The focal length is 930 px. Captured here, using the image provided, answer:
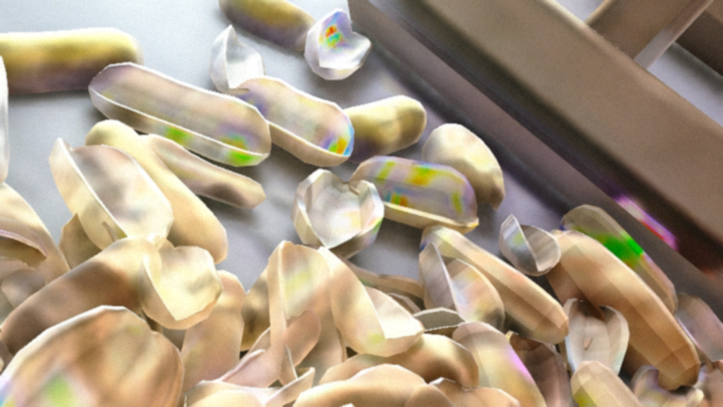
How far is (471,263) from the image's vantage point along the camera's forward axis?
0.710 feet

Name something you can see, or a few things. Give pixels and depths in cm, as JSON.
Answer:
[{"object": "white half shell", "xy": [335, 38], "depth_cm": 28.6}, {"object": "loose empty shell", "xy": [287, 110], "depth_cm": 23.3}]

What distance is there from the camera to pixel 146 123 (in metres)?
0.202

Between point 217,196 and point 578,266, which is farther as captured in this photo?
point 578,266

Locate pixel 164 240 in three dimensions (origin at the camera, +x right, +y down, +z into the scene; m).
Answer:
(-0.033, 0.006, 0.154)

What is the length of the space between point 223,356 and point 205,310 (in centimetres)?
1.2

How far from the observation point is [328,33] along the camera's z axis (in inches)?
11.08

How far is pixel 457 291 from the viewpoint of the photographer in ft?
0.700

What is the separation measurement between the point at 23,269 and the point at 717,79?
40.5cm

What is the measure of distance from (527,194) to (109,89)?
12.5cm

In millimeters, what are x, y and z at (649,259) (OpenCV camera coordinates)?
(77, 15, 248)

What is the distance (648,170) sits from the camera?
0.841ft

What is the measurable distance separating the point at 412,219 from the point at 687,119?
92mm

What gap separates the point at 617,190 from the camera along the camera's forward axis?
0.255 meters

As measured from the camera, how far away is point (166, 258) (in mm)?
156

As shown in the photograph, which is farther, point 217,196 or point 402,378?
point 217,196

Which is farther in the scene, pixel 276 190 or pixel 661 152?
pixel 661 152

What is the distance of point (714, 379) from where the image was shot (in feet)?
0.764
